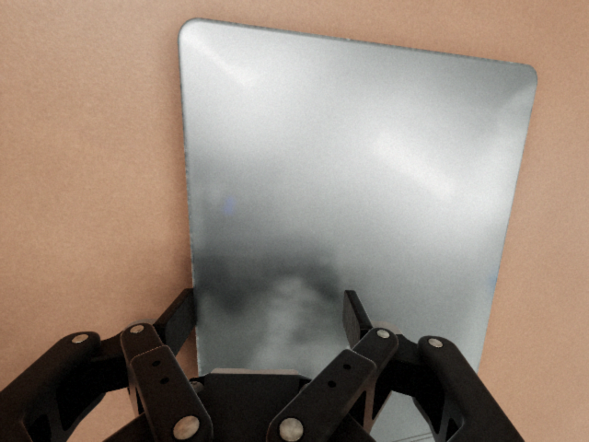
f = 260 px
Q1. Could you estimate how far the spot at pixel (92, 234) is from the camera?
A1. Approximately 5.5 inches

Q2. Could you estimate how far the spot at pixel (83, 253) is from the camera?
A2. Approximately 5.6 inches

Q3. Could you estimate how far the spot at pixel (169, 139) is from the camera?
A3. Approximately 5.5 inches

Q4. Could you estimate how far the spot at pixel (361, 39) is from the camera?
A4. Approximately 5.9 inches

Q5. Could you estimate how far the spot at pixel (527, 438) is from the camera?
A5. Approximately 10.8 inches

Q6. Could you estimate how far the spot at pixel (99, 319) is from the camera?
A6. Approximately 5.9 inches

